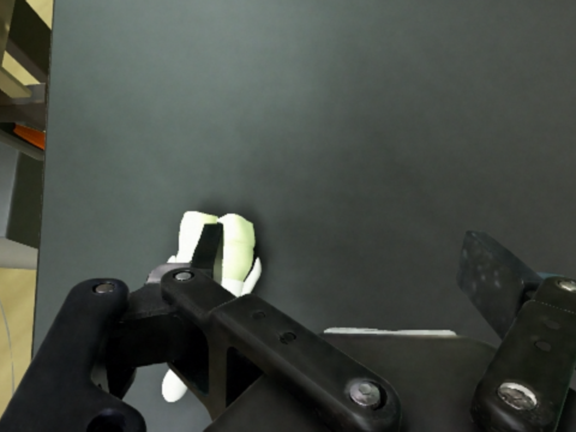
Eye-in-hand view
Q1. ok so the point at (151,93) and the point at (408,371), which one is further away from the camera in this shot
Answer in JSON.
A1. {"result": "point at (151,93)"}

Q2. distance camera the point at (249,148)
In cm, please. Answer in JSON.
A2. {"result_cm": 26.0}

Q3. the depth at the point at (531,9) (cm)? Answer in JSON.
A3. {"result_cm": 27.1}

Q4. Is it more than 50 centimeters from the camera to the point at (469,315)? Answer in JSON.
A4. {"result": false}

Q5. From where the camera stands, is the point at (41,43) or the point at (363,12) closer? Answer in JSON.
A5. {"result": "point at (363,12)"}

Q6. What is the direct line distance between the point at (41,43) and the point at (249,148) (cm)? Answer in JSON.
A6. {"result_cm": 54.4}

